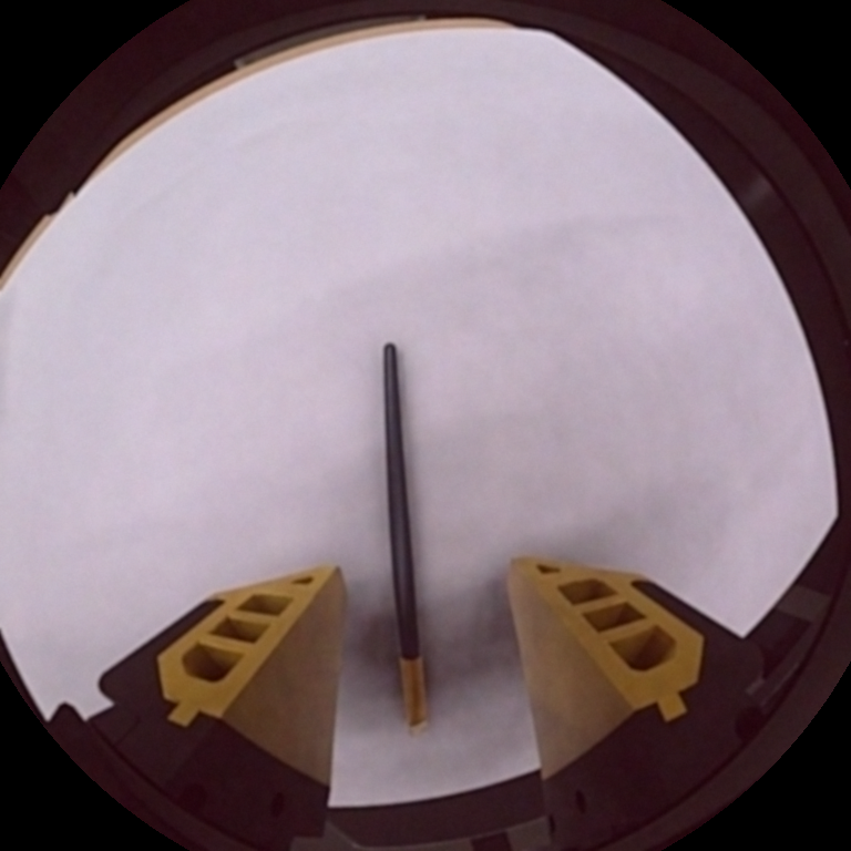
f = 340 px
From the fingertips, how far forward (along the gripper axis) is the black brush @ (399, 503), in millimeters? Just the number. 19
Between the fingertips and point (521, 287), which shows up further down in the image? The fingertips
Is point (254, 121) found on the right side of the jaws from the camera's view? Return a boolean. False
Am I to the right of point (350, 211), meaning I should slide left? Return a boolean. True
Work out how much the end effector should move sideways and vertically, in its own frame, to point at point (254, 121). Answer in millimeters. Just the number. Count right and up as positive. [-105, 204]
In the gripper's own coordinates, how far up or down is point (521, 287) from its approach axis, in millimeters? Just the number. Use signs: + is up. 79
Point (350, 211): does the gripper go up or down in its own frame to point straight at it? up
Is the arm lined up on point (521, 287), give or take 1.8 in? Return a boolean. False
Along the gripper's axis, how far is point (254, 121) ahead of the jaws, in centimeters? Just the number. 12.5
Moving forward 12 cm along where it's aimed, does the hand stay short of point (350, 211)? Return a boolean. False
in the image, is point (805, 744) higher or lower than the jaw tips Lower
